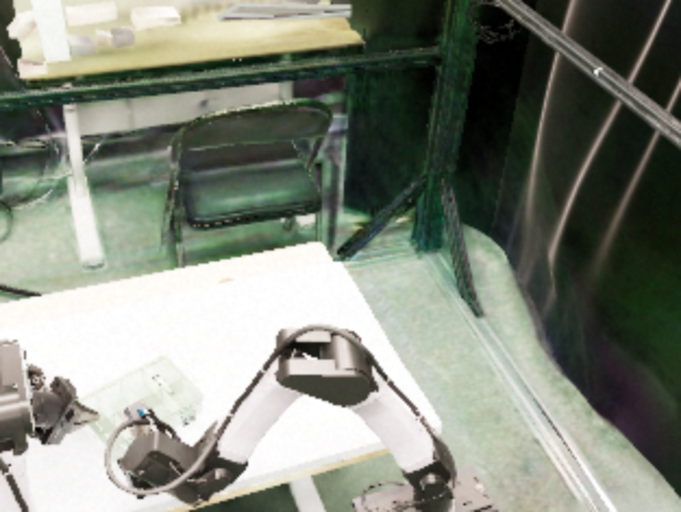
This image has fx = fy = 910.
So how far is the folding chair at (205, 155) from the surface at (355, 129)?
Just about 0.5 meters.
Has the folding chair at (205, 155) got more than 2 meters of space between it and the camera?
Yes.
which one is more distant the surface at (307, 177) or the surface at (314, 343)
I think the surface at (307, 177).
How far away does the surface at (558, 410) sit from the point where this was shot?
Looks like 2.5 meters.
